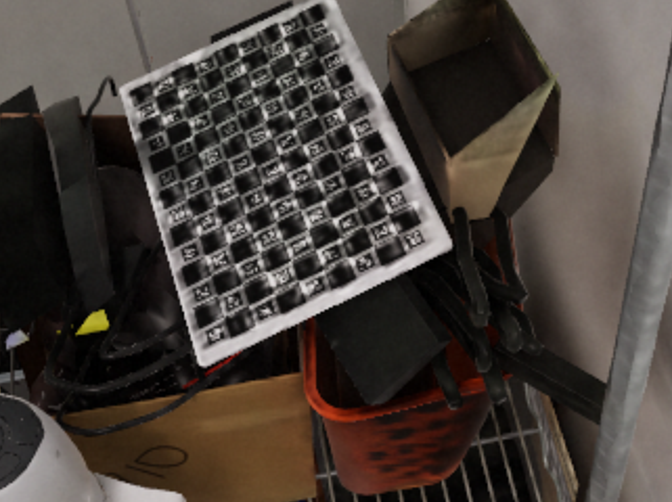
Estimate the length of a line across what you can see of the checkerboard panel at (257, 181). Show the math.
Real size: about 19.8 cm
Edge pixels: (159, 228), (391, 119)
Apparent size = sqrt((391 - 159)^2 + (228 - 119)^2) = 256 px
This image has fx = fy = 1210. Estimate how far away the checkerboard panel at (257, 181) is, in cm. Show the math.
Distance from the camera = focal length * real size / apparent size = 1210 * 19.8 / 256 = 93.6 cm
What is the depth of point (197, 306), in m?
0.884
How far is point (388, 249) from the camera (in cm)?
87.6
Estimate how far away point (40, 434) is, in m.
0.722
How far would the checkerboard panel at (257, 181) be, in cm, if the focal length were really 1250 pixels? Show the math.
Distance from the camera = focal length * real size / apparent size = 1250 * 19.8 / 256 = 96.7 cm
